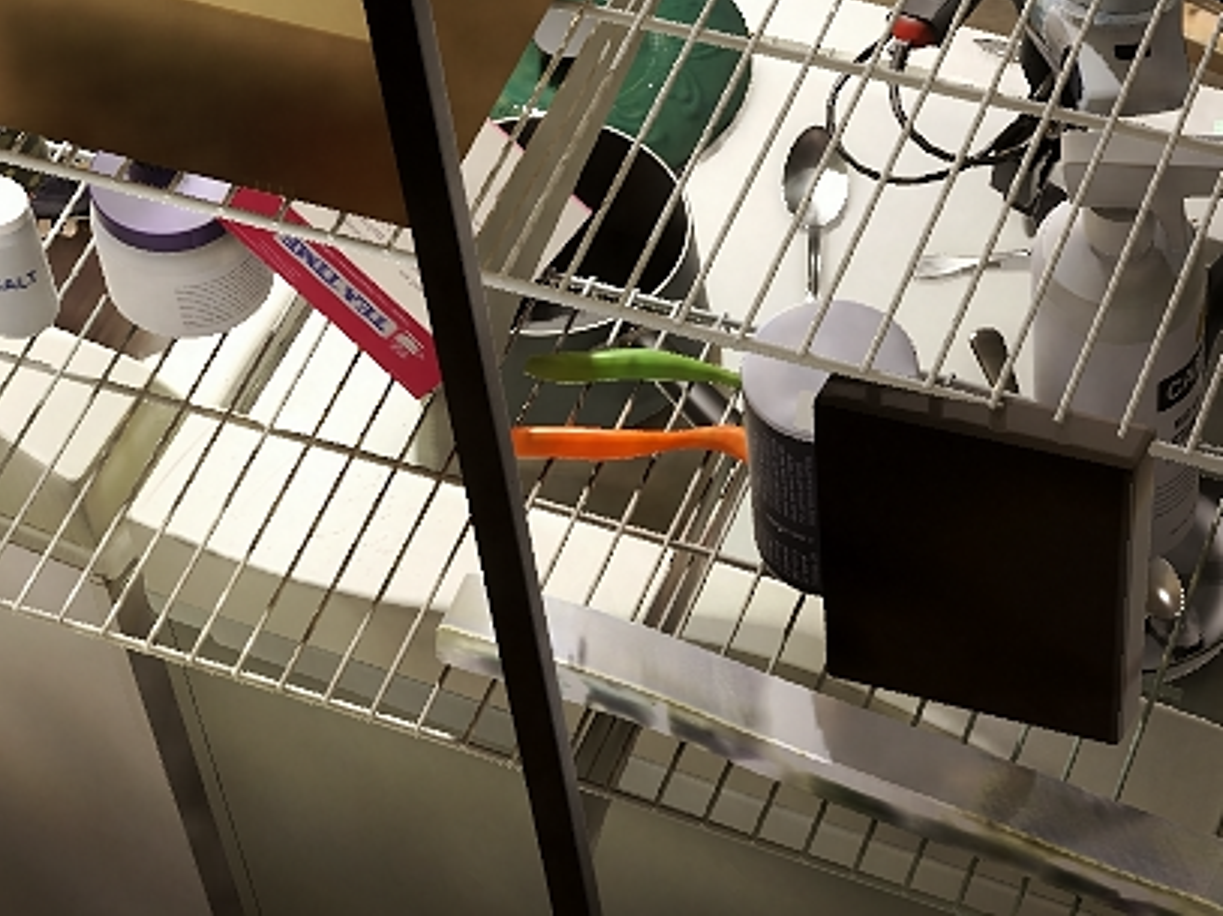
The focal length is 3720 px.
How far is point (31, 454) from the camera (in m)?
2.267
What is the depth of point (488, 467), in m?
1.583
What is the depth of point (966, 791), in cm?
172.6
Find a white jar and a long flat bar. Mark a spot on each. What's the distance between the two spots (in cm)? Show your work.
White jar: at (166, 307), depth ≈ 200.2 cm
Long flat bar: at (969, 809), depth ≈ 172.0 cm
Difference across the image ≈ 43.9 cm
Depth difference = 200.2 - 172.0 = 28.2 cm
Total distance = sqrt(difference across the image^2 + depth difference^2) = sqrt(43.9^2 + 28.2^2) = 52.2 cm
